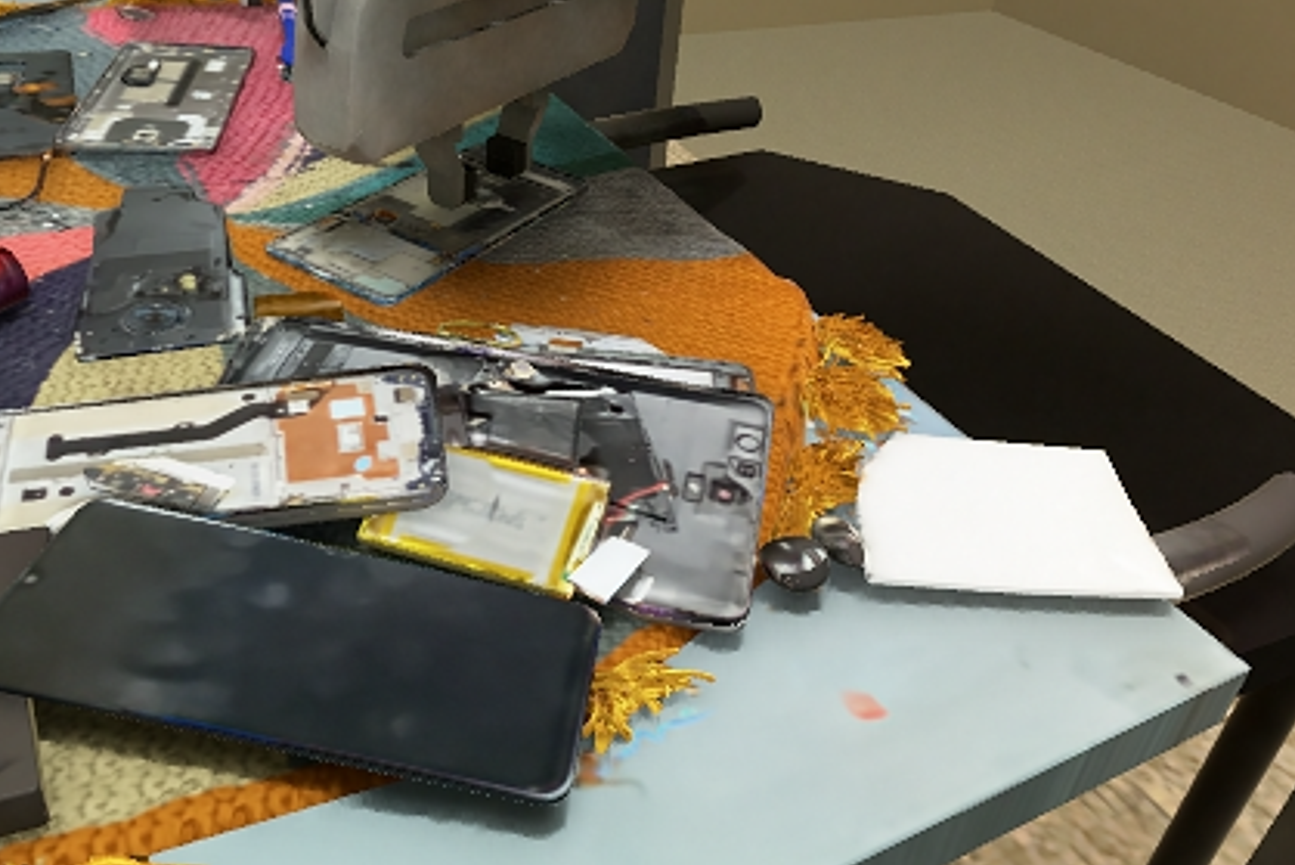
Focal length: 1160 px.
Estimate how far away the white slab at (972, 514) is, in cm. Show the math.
True size: about 9.4 cm
Edges: (855, 506), (1143, 526)
Apparent size = sqrt((1143 - 855)^2 + (526 - 506)^2) = 289 px
Distance = focal length * true size / apparent size = 1160 * 9.4 / 289 = 37.7 cm
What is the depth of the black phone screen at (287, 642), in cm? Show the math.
True size: about 15.9 cm
Edges: (12, 584), (588, 706)
Apparent size = sqrt((588 - 12)^2 + (706 - 584)^2) = 589 px
Distance = focal length * true size / apparent size = 1160 * 15.9 / 589 = 31.3 cm
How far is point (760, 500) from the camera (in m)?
0.37
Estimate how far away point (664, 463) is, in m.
0.39
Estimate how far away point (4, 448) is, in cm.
38.0
